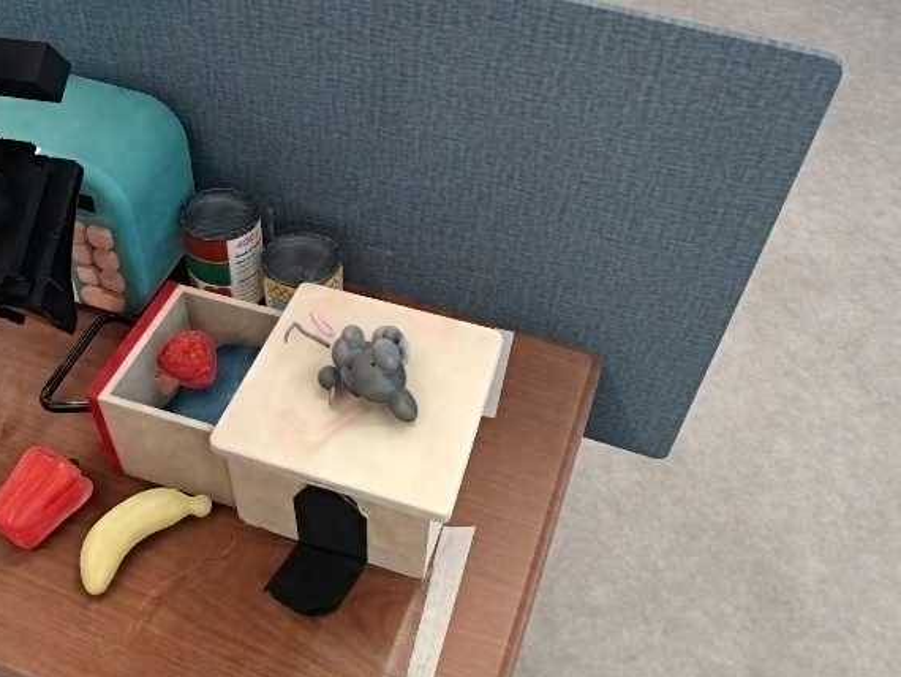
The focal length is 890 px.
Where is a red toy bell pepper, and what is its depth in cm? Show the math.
Location: (33, 513)
Endpoints: (14, 470), (63, 520)
Apparent span = √((63 − 14)² + (520 − 470)²) = 70 px
Actual span ≈ 4.7 cm
Depth = focal length × actual span ÷ apparent span = 890 × 4.7 ÷ 70 = 59.8 cm
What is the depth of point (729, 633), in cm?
129.7
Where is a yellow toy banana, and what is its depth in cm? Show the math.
Location: (139, 508)
Endpoints: (80, 570), (183, 493)
Apparent span = √((183 − 80)² + (570 − 493)²) = 129 px
Actual span ≈ 8.2 cm
Depth = focal length × actual span ÷ apparent span = 890 × 8.2 ÷ 129 = 56.6 cm
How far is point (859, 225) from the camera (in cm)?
190.8
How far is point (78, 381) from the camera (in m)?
0.696
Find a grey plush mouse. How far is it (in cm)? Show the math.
Location: (372, 363)
Endpoints: (318, 374), (406, 374)
Apparent span = 406 − 318 = 88 px
Actual span ≈ 5.7 cm
Depth = focal length × actual span ÷ apparent span = 890 × 5.7 ÷ 88 = 57.6 cm
